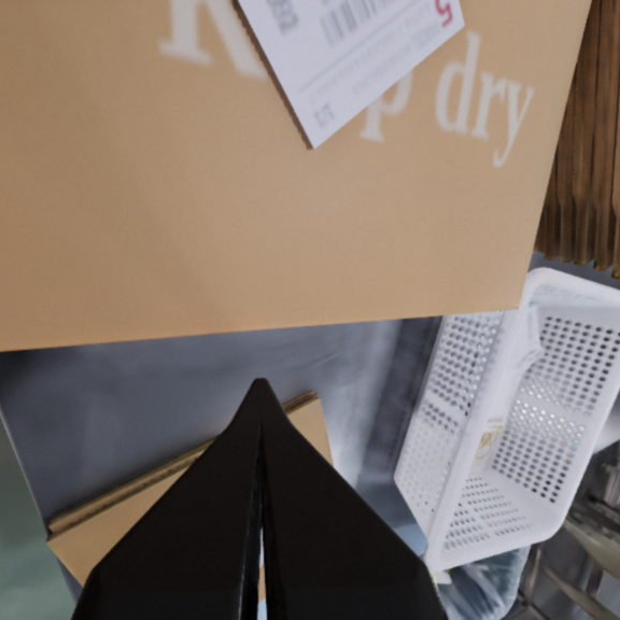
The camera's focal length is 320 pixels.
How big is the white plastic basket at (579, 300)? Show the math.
True span ≈ 40.0 cm
Edge pixels: (438, 571), (565, 273)
Apparent span = sqrt((565 - 438)^2 + (571 - 273)^2) = 324 px
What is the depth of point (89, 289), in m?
0.090
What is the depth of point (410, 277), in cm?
13.9
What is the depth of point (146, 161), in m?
0.088
